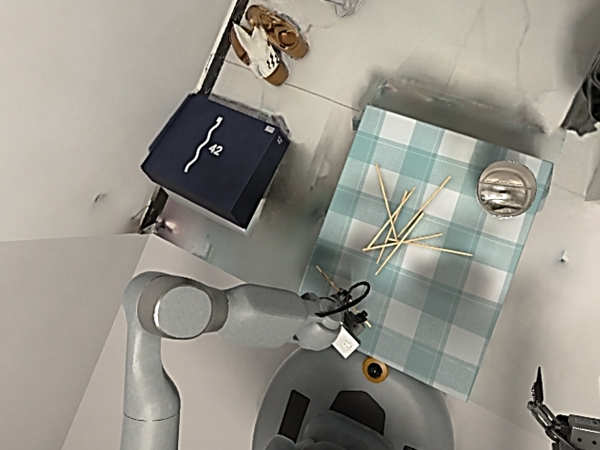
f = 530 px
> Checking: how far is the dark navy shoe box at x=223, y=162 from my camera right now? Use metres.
In this image, the depth of the dark navy shoe box at x=223, y=162 is roughly 1.73 m.
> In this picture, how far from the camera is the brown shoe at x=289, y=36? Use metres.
The z-distance from the camera to the brown shoe at x=289, y=36 is 1.86 m.
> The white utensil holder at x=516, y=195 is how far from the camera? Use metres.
The scene depth at the white utensil holder at x=516, y=195 is 1.28 m.
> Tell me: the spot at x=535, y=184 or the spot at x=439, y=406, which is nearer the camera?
Of the spot at x=439, y=406 and the spot at x=535, y=184, the one nearer the lens is the spot at x=535, y=184.
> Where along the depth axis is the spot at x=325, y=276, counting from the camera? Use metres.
As far as I can tell, the spot at x=325, y=276 is 1.41 m from the camera.
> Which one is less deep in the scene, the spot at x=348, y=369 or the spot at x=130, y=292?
Weighing the spot at x=348, y=369 against the spot at x=130, y=292 for camera distance, the nearer is the spot at x=130, y=292.
